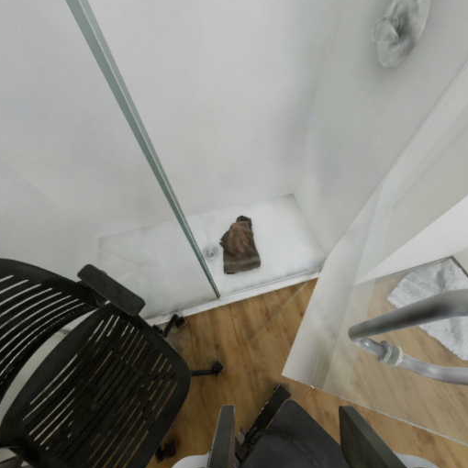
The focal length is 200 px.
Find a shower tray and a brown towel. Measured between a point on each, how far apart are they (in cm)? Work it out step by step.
Shower tray: pixel (284, 246), depth ~ 145.8 cm
Brown towel: pixel (242, 249), depth ~ 141.2 cm
Offset in the image plane ~ 30.0 cm
Depth offset = 145.8 - 141.2 = 4.6 cm
Straight-line distance = sqrt(offset in the image plane**2 + depth offset**2) = sqrt(30.0**2 + 4.6**2) = 30.4 cm
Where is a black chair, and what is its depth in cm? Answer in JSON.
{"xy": [95, 293], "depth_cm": 62.8}
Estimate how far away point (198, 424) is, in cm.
100.6
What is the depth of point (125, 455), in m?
0.59
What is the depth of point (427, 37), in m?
0.56
